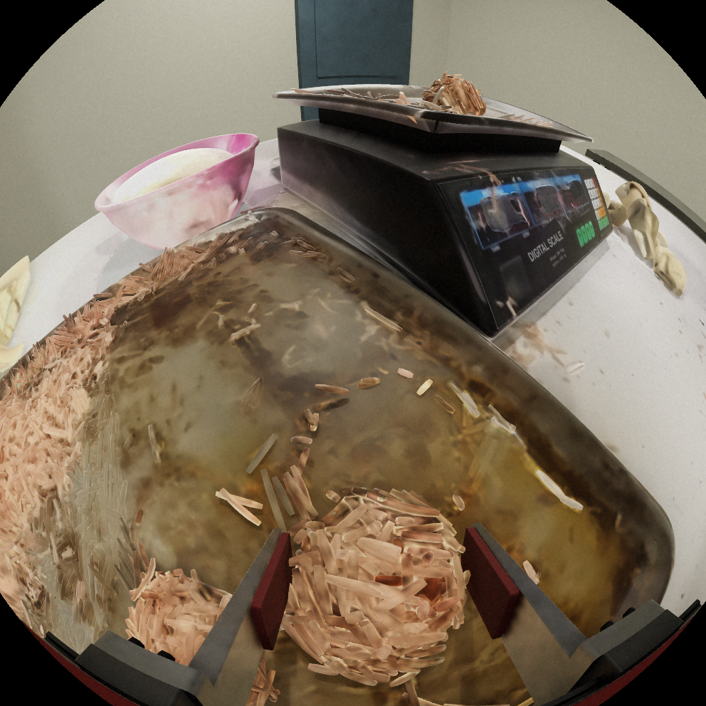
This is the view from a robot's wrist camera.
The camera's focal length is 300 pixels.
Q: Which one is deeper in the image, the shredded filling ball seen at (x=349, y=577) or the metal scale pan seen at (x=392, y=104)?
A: The more distant is the metal scale pan.
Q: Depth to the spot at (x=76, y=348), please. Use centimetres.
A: It's 17.1 centimetres away.
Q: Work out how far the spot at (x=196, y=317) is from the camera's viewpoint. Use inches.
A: Maybe 7.5 inches.
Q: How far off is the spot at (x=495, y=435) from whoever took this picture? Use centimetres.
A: It's 14.0 centimetres away.
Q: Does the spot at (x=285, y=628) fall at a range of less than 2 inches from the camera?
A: nope
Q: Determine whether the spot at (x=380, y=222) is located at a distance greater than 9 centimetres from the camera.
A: yep
